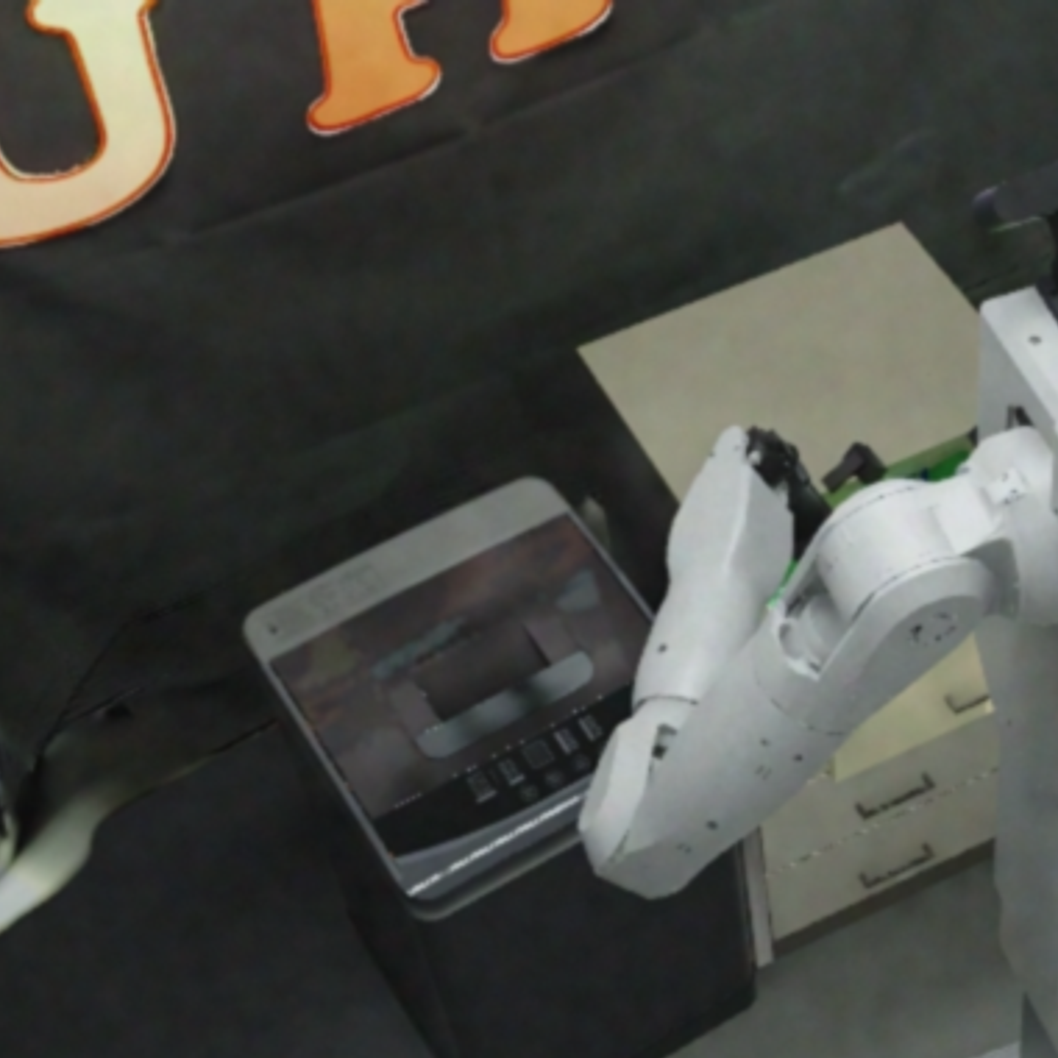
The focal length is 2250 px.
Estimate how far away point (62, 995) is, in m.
3.261
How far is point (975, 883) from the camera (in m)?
3.301
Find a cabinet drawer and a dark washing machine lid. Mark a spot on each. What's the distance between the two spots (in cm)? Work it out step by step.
Cabinet drawer: pixel (934, 836), depth: about 320.2 cm
Dark washing machine lid: pixel (371, 680), depth: about 270.0 cm
Gap in the image plane: about 74.1 cm
Depth gap = 320.2 - 270.0 = 50.2 cm
Total distance = sqrt(gap in the image plane^2 + depth gap^2) = sqrt(74.1^2 + 50.2^2) = 89.5 cm
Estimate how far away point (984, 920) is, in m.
3.262
